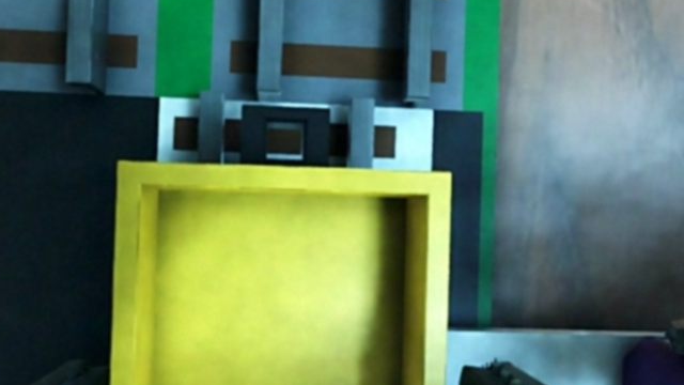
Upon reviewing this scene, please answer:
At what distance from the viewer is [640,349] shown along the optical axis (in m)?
0.130

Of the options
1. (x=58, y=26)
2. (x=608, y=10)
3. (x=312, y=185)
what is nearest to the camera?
(x=312, y=185)

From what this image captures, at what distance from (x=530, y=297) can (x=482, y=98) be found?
5.9 centimetres

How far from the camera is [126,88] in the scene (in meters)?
0.119

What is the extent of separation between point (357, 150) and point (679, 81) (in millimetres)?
104

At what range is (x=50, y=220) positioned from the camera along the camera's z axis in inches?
4.50

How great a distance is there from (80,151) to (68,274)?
3.3 cm

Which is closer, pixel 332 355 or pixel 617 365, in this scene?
pixel 332 355

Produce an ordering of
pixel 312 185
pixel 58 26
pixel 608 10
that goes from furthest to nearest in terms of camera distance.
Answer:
pixel 608 10 → pixel 58 26 → pixel 312 185

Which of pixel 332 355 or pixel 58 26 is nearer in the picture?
pixel 332 355

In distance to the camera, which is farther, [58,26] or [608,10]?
[608,10]

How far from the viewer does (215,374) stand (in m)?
0.084

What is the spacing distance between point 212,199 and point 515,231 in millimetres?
93

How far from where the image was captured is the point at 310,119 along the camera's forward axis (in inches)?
3.68

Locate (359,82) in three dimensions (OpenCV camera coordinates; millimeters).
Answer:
(4, -30, 129)

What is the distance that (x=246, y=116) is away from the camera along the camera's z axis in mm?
91

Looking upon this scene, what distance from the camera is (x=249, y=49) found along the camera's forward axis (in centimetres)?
12.5

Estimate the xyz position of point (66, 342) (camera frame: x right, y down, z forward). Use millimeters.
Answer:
(-74, 40, 113)

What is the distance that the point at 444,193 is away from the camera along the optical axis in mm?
80

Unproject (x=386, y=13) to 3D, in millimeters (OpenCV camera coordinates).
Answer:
(11, -50, 132)

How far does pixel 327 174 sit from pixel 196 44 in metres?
0.070

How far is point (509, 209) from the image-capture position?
140mm

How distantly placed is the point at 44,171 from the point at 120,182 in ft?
0.201
